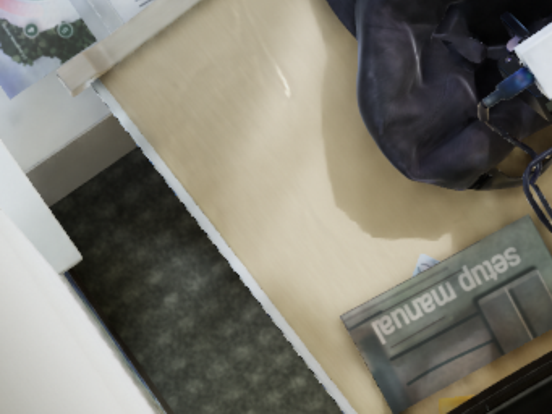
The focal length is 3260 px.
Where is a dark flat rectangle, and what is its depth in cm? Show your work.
Pixel: (523, 282)
Edge pixels: (362, 359), (551, 256)
Apparent size = √((551 - 362)² + (359 - 256)²) = 215 px
True size ≈ 15.3 cm
Distance from the camera = focal length · true size / apparent size = 3260 · 15.3 / 215 = 232.0 cm
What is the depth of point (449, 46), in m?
2.327
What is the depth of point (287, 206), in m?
2.310
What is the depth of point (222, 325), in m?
2.985
